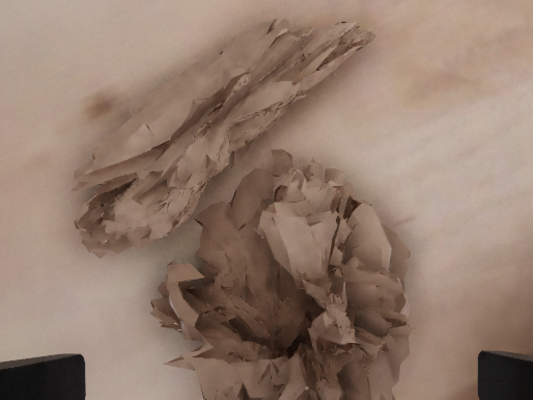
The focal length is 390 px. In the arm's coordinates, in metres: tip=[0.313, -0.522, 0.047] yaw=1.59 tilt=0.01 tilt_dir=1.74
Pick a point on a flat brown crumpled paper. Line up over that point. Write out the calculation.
Flat brown crumpled paper: pixel (164, 190)
Going straight down, the gripper lands at: (277, 302)
Error right in the image ≈ -0.028 m
Error up in the image ≈ 0.035 m
Image right, in the arm's axes = (cos(yaw), sin(yaw)) = (cos(1.59), sin(1.59)) = (-0.019, 1.000)
Image up, in the arm's axes = (-sin(yaw), cos(yaw)) = (-1.000, -0.019)
Move = error right × image right + error up × image up = -0.028 × (-0.019, 1.000) + 0.035 × (-1.000, -0.019) = (-0.034, -0.029) m
New position = tip + move = (0.313, -0.522) + (-0.034, -0.029) = (0.279, -0.551) m
Distance to move = √((-0.034)² + (-0.029)²) = 0.045 m
Already lined up (within 0.02 m)? 0.045 ≥ 0.02, so no
